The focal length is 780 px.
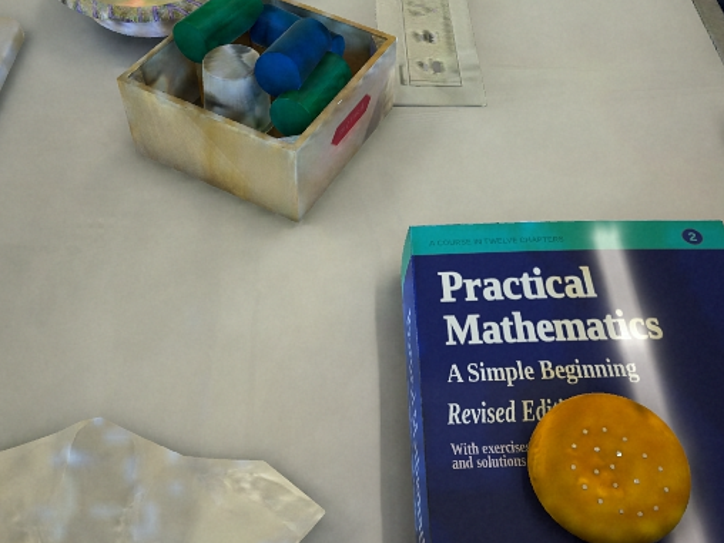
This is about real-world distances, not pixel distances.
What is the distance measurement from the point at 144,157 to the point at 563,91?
31.2 centimetres

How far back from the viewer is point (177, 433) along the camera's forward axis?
40.7 centimetres

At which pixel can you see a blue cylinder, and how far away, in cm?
(275, 69), 46.7 cm

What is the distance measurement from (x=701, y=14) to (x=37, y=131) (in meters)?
0.542

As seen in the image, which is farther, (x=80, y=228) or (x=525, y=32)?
(x=525, y=32)

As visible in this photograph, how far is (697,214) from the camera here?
51.1 centimetres

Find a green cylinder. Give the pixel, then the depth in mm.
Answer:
(224, 29), 505 mm

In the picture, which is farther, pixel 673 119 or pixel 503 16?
pixel 503 16

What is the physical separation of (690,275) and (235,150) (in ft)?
0.892

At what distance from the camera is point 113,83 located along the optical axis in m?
0.578

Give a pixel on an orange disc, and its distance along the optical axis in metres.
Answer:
(609, 448), 0.328 metres

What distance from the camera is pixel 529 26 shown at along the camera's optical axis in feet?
2.094

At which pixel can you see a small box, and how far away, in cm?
[215, 161], 49.4 cm

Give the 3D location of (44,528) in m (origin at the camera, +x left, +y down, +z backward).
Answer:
(0.138, 0.112, -0.349)

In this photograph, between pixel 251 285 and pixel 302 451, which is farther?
pixel 251 285

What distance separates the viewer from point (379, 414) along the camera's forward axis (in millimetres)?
416

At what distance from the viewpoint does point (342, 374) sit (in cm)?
43.0

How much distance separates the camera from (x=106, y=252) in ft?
1.572

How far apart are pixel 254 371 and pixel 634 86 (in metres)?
0.373

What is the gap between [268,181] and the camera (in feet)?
1.578

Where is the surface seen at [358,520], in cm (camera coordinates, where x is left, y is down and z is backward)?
(0.2, 12.0, -38.1)
